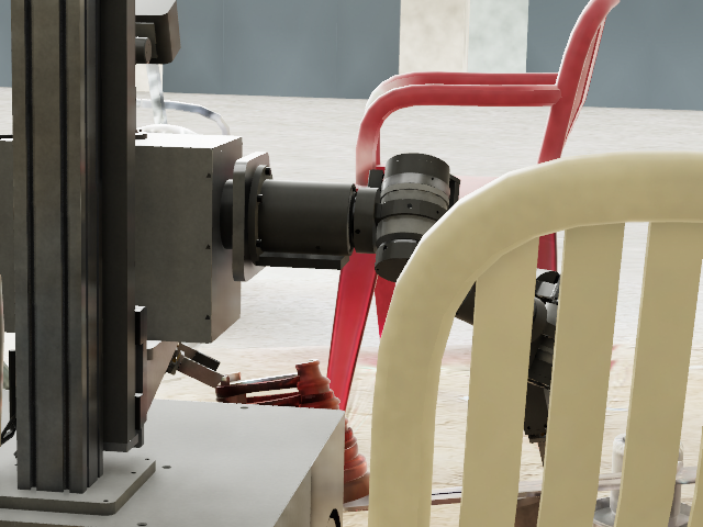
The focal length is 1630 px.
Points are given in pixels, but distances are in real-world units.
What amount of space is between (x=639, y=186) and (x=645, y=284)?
0.239 ft

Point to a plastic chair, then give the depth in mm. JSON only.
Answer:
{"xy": [589, 209], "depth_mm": 981}

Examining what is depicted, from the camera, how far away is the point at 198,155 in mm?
2016

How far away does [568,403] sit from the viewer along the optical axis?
3.435 ft

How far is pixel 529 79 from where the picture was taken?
11.866 ft

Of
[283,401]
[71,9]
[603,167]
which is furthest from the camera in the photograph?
[283,401]

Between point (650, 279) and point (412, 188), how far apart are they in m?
1.044

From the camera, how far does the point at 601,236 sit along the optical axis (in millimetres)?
1005

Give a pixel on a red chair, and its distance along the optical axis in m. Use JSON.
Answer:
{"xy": [536, 91], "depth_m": 3.156}

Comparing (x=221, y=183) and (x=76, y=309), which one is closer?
(x=76, y=309)

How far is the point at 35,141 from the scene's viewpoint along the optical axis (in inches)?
72.27

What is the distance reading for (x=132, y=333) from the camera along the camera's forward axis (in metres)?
1.962

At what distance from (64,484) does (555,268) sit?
1.446 meters

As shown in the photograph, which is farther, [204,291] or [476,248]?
[204,291]

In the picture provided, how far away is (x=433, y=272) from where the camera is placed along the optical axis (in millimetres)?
1020

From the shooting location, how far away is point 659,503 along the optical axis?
1.073 meters

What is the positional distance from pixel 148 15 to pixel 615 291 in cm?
121.9

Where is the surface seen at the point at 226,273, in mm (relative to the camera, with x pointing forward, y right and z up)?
(2124, -162, -14)

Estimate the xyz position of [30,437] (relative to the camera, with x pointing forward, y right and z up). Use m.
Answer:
(1.898, -0.374, -0.203)
